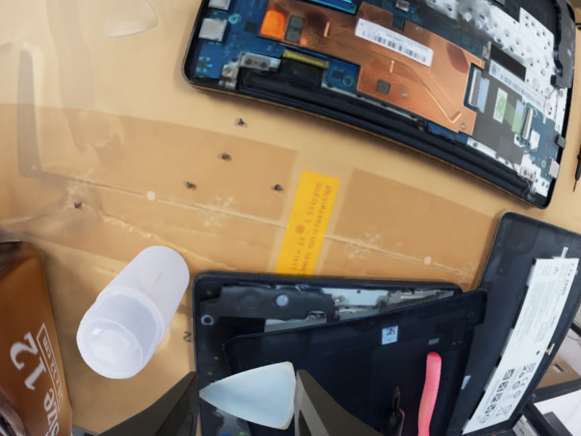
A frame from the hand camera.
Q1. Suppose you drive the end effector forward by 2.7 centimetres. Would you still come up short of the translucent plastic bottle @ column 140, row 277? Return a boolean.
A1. True

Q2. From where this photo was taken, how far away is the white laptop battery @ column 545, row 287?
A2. 22 centimetres

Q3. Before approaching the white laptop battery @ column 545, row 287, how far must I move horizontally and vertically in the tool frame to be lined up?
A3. Right 28 centimetres / down 3 centimetres

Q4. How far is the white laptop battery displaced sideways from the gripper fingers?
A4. Right 28 centimetres

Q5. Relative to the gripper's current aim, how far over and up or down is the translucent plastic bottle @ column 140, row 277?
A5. Left 6 centimetres / up 2 centimetres

